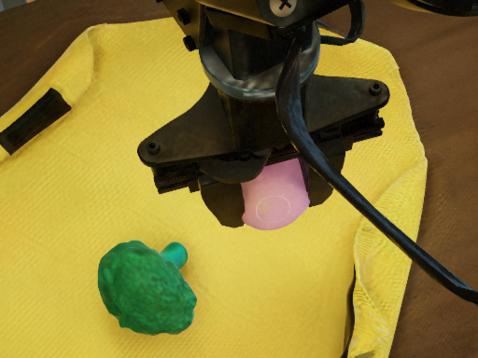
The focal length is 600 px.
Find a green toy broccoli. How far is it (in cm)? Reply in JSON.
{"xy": [155, 292], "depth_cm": 28.4}
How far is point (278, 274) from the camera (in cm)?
33.2
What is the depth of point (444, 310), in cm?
32.1
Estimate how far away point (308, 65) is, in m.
0.19
